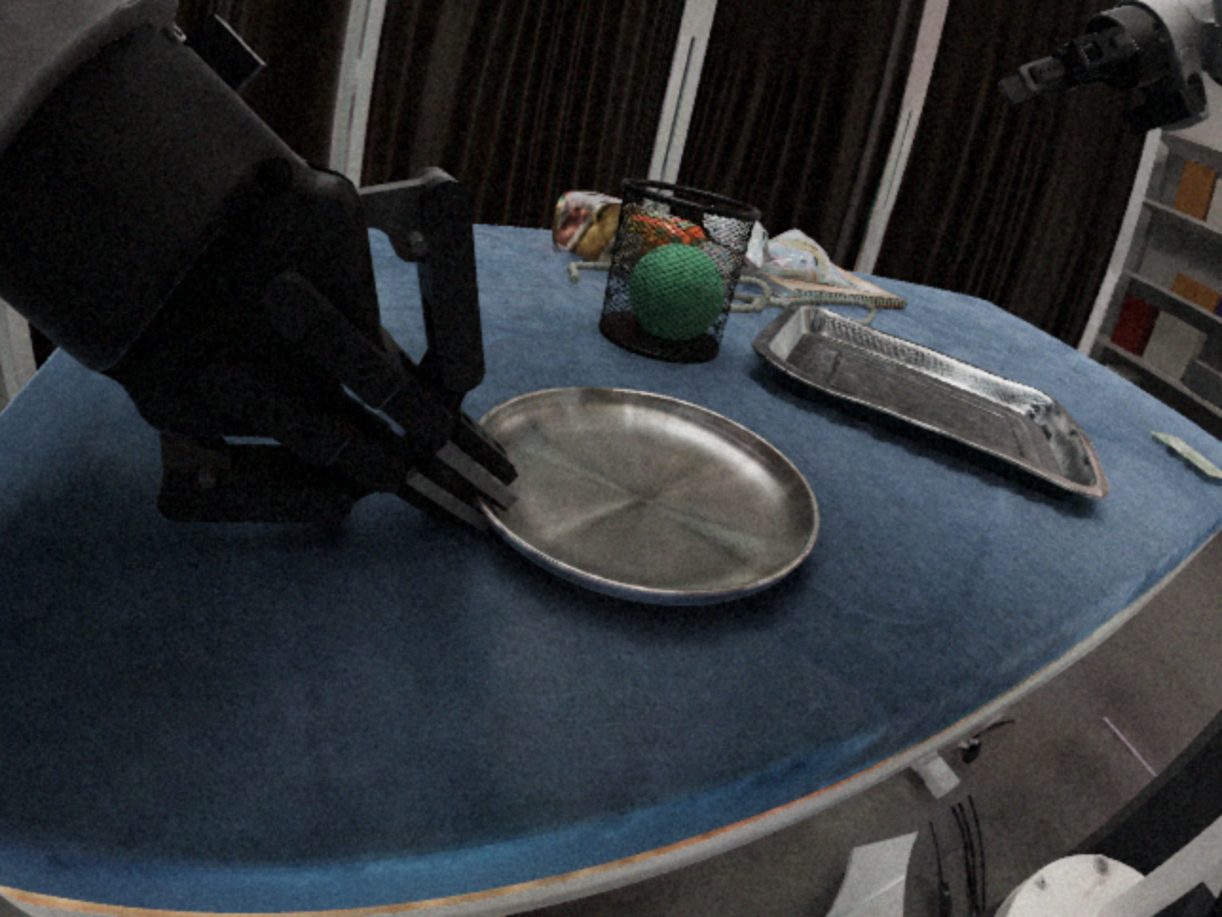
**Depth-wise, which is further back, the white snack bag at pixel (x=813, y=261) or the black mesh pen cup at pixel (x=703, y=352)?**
white snack bag

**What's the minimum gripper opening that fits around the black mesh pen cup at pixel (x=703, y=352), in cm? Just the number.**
8

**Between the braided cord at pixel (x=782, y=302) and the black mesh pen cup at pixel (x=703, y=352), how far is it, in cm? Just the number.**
19

